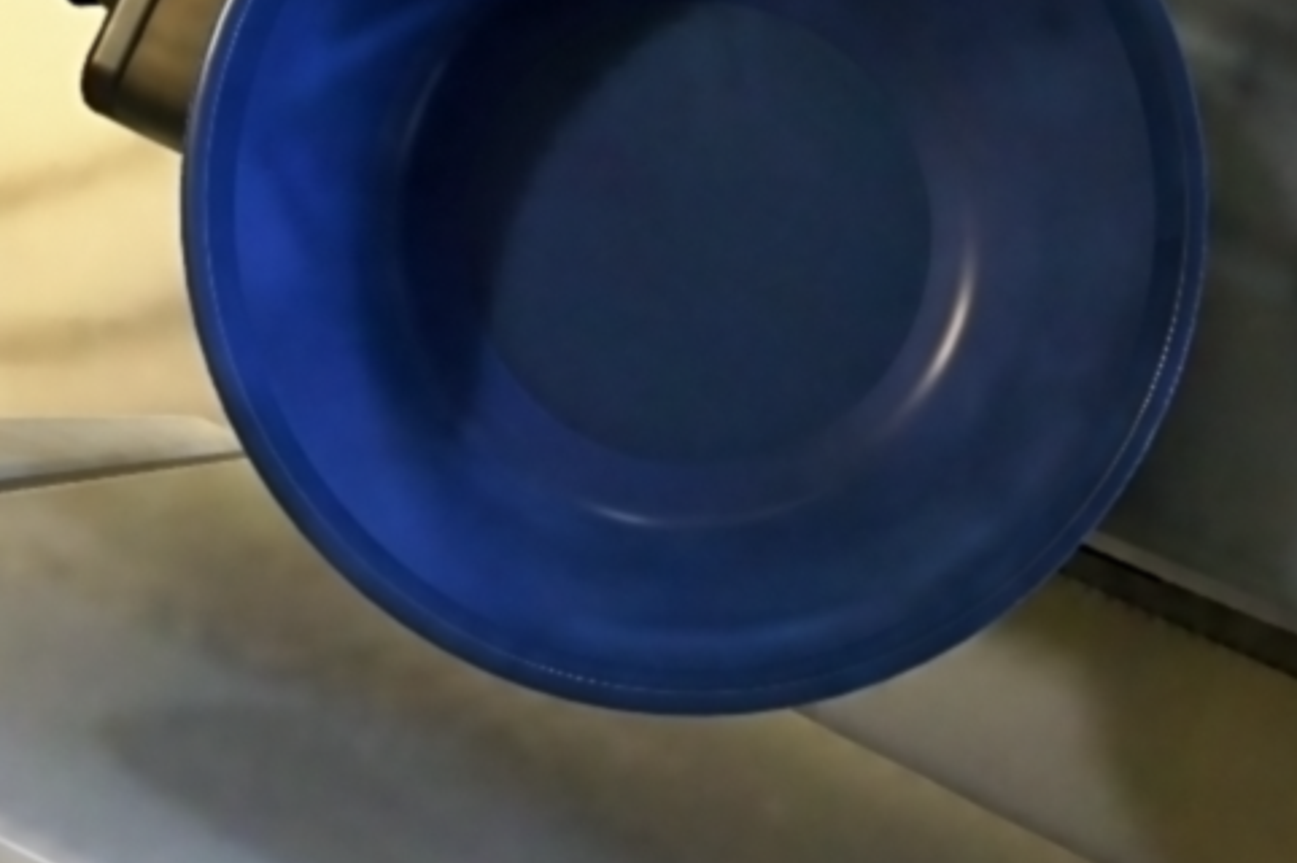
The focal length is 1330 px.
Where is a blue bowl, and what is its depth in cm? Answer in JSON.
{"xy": [578, 128], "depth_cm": 18.9}
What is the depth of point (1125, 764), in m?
0.443
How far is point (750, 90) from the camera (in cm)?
19.0
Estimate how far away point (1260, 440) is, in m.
0.194
